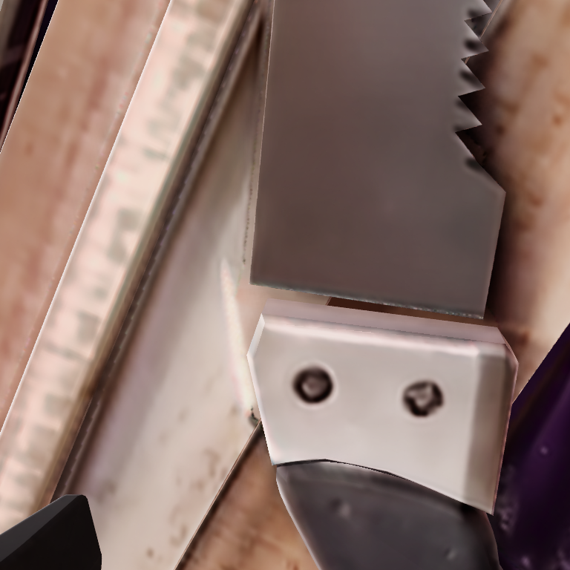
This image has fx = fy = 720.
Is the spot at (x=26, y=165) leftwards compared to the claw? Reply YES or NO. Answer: YES
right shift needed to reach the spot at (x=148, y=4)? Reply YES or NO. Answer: NO
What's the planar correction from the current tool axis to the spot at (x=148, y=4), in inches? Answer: It's 2.3 in left and 2.4 in up in the gripper's frame.
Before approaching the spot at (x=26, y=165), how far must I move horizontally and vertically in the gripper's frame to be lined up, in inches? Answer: In the gripper's own frame, pointing the fingers straight at the spot at (x=26, y=165) calls for a shift of 3.7 in left and 0.9 in up.
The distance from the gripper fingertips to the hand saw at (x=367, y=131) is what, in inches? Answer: 3.7 in.
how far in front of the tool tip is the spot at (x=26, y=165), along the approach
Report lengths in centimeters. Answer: 10.1 cm forward.
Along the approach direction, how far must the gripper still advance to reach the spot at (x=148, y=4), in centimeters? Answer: Estimated 10.9 cm.
